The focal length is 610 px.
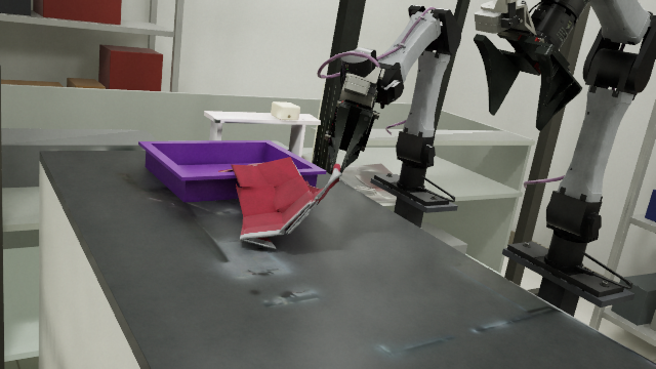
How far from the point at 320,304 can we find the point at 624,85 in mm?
615

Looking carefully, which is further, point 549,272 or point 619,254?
point 619,254

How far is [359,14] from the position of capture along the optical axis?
180.7 cm

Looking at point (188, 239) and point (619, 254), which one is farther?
point (619, 254)

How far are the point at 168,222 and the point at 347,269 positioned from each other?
353 mm

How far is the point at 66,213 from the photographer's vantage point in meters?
1.17

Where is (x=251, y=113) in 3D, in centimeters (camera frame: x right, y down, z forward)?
(-21.4, -20.0, 170.7)

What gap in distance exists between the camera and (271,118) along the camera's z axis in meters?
1.68

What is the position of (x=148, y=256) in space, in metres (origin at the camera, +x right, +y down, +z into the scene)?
(-0.293, 0.118, 0.991)

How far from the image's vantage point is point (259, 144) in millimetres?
1600

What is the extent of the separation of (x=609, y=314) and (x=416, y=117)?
63.21 inches

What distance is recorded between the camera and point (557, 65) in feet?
2.65

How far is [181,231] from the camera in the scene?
1.11 metres

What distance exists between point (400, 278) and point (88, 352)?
542 millimetres

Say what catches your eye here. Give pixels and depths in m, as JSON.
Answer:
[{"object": "small cream box", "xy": [285, 112], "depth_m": 1.670}, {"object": "red garment", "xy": [263, 216], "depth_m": 1.192}]

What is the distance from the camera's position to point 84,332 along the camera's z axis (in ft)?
3.45

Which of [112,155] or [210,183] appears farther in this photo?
[112,155]

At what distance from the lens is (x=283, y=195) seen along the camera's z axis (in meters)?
1.24
